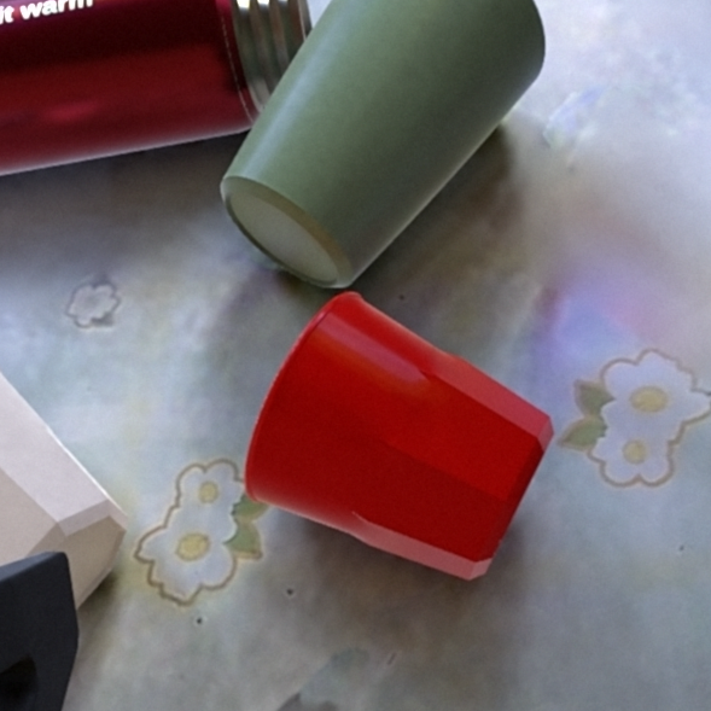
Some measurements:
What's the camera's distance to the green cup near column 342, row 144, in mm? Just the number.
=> 258
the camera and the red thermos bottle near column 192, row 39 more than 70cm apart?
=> no
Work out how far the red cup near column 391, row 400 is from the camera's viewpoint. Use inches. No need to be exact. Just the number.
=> 8
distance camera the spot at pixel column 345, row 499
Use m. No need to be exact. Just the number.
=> 0.21
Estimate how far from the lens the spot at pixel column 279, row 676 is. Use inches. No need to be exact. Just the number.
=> 9
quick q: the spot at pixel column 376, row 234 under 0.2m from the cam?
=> no
